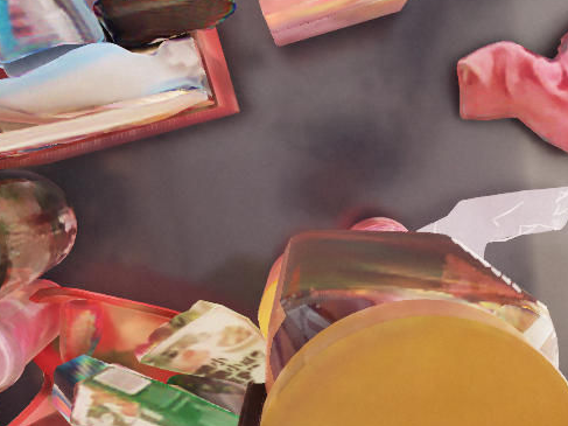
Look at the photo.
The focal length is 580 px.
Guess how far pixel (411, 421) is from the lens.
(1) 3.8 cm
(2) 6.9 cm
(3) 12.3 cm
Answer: (3)
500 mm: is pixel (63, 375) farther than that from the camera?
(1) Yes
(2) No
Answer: (2)
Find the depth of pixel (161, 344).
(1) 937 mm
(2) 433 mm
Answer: (2)
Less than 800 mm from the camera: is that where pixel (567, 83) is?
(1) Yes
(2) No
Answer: (1)
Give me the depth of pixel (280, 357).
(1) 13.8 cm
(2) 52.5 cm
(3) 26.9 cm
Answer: (1)
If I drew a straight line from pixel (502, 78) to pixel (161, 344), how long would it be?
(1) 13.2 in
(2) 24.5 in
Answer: (1)
